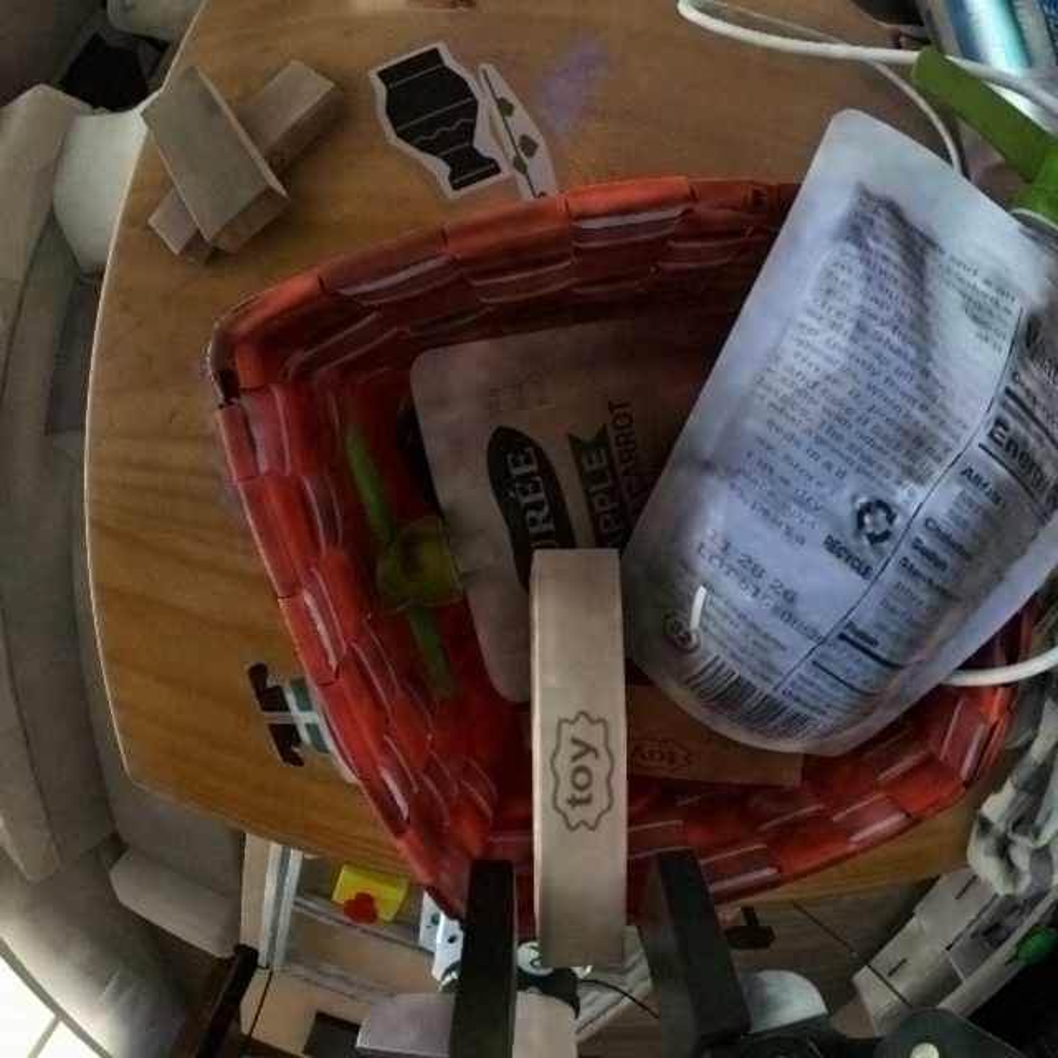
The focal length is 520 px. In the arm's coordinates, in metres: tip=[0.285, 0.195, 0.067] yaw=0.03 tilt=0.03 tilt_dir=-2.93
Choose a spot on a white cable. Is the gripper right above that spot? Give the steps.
White cable: at (815, 48)
Where the gripper would land: (576, 817)
Offset right in the image ≈ 0.052 m
Offset up in the image ≈ 0.166 m
Image right, in the arm's axes = (cos(yaw), sin(yaw)) = (cos(0.03), sin(0.03)) = (1.000, 0.030)
Image up, in the arm's axes = (-sin(yaw), cos(yaw)) = (-0.030, 1.000)
Move = offset right * image right + offset up * image up = 0.052 * (1.000, 0.030) + 0.166 * (-0.030, 1.000) = (0.047, 0.168) m
Target = tip + move = (0.285, 0.195) + (0.047, 0.168) = (0.332, 0.363) m
Length of the move = sqrt(0.047^2 + 0.168^2) = 0.174 m
Lined up (within 0.02 m)? 0.174 >= 0.02, so no
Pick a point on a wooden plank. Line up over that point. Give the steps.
Wooden plank: at (217, 172)
Where the gripper would land: (576, 817)
Offset right in the image ≈ -0.101 m
Offset up in the image ≈ 0.157 m
Image right, in the arm's axes = (cos(yaw), sin(yaw)) = (cos(0.03), sin(0.03)) = (1.000, 0.030)
Image up, in the arm's axes = (-sin(yaw), cos(yaw)) = (-0.030, 1.000)
Move = offset right * image right + offset up * image up = -0.101 * (1.000, 0.030) + 0.157 * (-0.030, 1.000) = (-0.106, 0.154) m
Target = tip + move = (0.285, 0.195) + (-0.106, 0.154) = (0.179, 0.349) m
Length of the move = sqrt((-0.106)^2 + 0.154^2) = 0.187 m
Lined up before the move (within 0.02 m)? 0.187 >= 0.02, so no
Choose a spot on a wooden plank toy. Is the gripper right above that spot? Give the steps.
Wooden plank toy: at (300, 88)
Where the gripper would land: (576, 817)
Offset right in the image ≈ -0.084 m
Offset up in the image ≈ 0.193 m
Image right, in the arm's axes = (cos(yaw), sin(yaw)) = (cos(0.03), sin(0.03)) = (1.000, 0.030)
Image up, in the arm's axes = (-sin(yaw), cos(yaw)) = (-0.030, 1.000)
Move = offset right * image right + offset up * image up = -0.084 * (1.000, 0.030) + 0.193 * (-0.030, 1.000) = (-0.090, 0.190) m
Target = tip + move = (0.285, 0.195) + (-0.090, 0.190) = (0.195, 0.385) m
Length of the move = sqrt((-0.090)^2 + 0.190^2) = 0.210 m
Lined up (within 0.02 m)? 0.210 >= 0.02, so no
